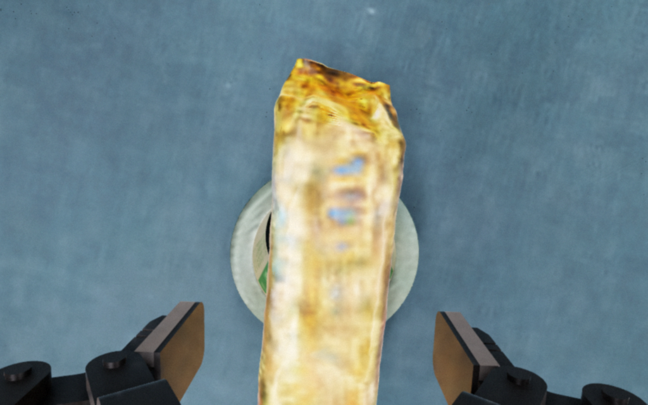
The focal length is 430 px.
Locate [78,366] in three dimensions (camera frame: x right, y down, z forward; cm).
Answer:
(-16.5, 11.0, 29.2)

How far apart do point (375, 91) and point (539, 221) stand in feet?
0.472

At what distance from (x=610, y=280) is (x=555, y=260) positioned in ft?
0.123

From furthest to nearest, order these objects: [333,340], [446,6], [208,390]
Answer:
[208,390] > [446,6] > [333,340]

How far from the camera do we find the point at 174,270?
28.0cm

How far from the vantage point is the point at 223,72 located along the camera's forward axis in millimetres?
258

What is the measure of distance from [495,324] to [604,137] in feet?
0.434

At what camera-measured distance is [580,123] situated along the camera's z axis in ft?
0.847

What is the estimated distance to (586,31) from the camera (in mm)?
250

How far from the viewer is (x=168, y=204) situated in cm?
27.3

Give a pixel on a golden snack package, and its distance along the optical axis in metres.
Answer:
(319, 255), 0.180 metres

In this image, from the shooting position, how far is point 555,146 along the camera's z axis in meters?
0.261

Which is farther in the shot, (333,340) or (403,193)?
(403,193)

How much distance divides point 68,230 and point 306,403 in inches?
7.50

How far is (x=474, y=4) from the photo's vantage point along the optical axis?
0.816 ft

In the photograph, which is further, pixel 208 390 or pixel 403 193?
pixel 208 390

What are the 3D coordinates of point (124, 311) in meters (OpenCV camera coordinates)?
(-0.131, 0.072, 0.285)

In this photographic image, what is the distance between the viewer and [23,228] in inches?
10.92
